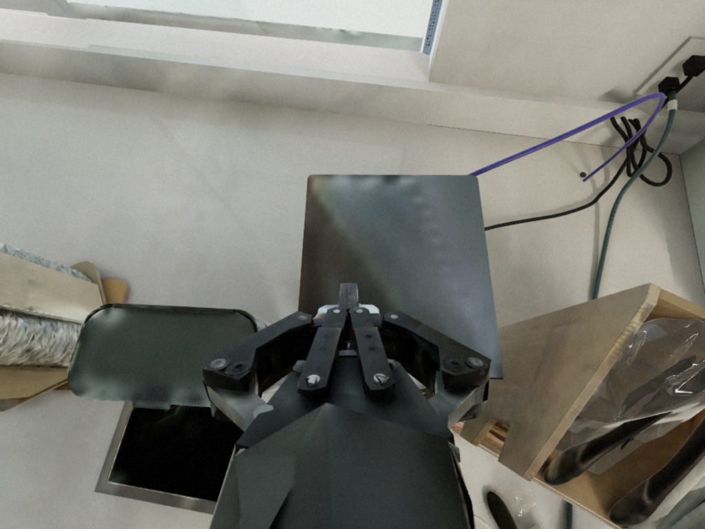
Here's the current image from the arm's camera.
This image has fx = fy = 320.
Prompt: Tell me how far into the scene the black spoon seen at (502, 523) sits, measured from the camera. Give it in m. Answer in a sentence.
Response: Measured from the camera, the black spoon seen at (502, 523) is 0.519 m away.

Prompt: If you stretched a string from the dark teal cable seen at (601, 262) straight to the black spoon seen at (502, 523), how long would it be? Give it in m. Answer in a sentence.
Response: Between the dark teal cable seen at (601, 262) and the black spoon seen at (502, 523), the distance is 0.525 m.

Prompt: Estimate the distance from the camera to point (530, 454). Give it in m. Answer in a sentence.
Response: In camera coordinates, point (530, 454) has a depth of 0.287 m.

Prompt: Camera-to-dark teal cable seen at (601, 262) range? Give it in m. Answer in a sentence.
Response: The depth at the dark teal cable seen at (601, 262) is 0.664 m.

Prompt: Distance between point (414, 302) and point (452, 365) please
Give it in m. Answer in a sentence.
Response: Going straight from point (414, 302) to point (452, 365) covers 0.196 m.

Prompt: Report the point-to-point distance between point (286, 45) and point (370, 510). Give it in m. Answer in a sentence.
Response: The distance separating point (286, 45) and point (370, 510) is roughly 0.905 m.

